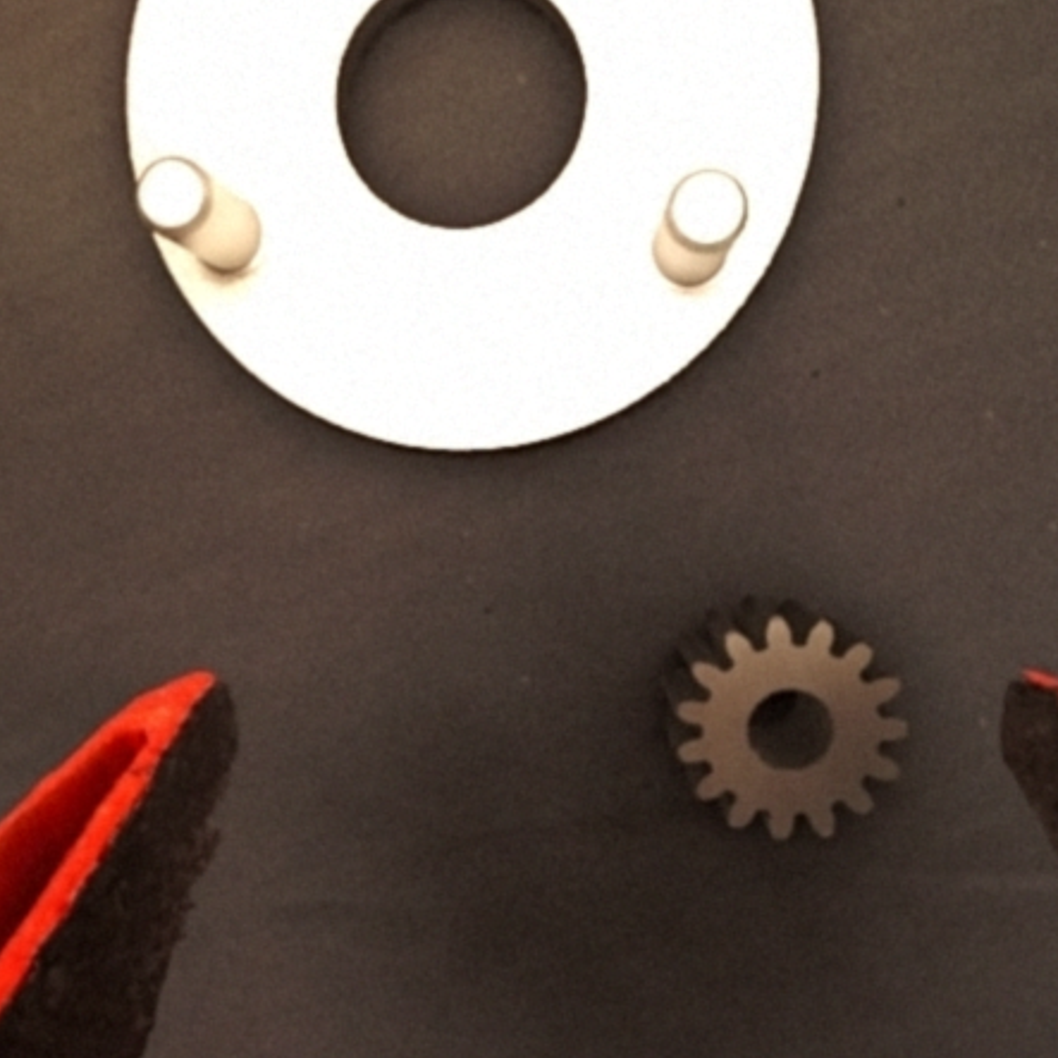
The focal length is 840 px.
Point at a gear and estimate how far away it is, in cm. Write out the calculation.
Pixel: (834, 657)
Opposite edges: (683, 635), (866, 790)
Size in the image = √((866 − 683)² + (790 − 635)²) = 240 px
Physical size ≈ 4.5 cm
Depth = focal length × physical size ÷ size in the image = 840 × 4.5 ÷ 240 = 15.8 cm
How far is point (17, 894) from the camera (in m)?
0.07
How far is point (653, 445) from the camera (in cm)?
17.6
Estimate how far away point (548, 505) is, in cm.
17.9
